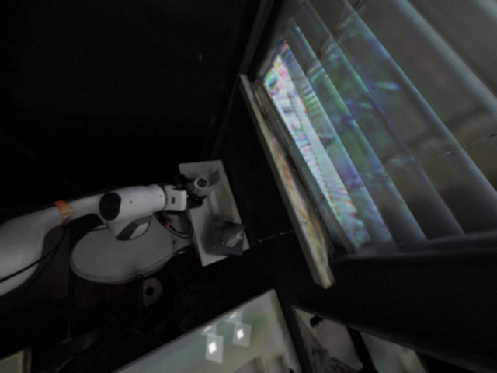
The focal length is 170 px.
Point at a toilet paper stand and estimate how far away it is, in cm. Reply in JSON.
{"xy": [140, 308], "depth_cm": 65.8}
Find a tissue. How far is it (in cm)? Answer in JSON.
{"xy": [233, 235], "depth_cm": 52.9}
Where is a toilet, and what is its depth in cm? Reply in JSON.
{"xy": [125, 277], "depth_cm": 85.2}
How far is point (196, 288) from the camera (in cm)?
110.9
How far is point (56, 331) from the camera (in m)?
0.844
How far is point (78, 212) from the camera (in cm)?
44.2
